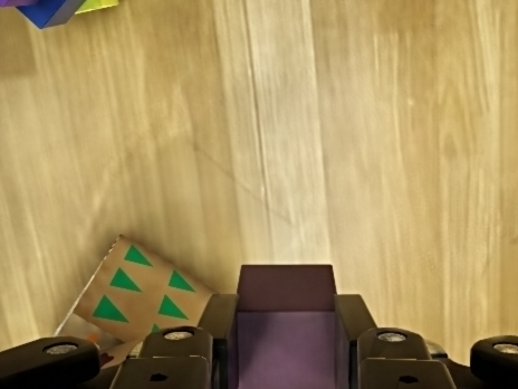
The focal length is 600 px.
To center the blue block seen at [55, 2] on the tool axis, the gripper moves 0.079 m to the left and 0.095 m up.
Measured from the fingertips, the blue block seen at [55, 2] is 0.135 m away.
